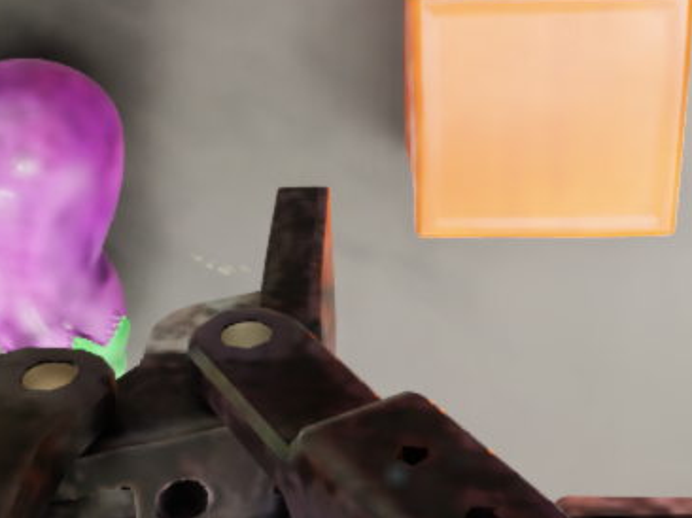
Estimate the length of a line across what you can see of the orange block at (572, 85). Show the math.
True span ≈ 4.8 cm
Opposite edges: (405, 85), (688, 85)
Apparent span = 688 - 405 = 283 px
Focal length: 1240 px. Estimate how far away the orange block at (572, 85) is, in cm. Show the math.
Distance from the camera = focal length * true span / apparent span = 1240 * 4.8 / 283 = 21.0 cm
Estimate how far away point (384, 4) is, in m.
0.255
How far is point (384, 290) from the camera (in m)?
0.281
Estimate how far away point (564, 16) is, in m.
0.209
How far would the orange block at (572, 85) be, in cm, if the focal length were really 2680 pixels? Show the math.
Distance from the camera = focal length * true span / apparent span = 2680 * 4.8 / 283 = 45.5 cm
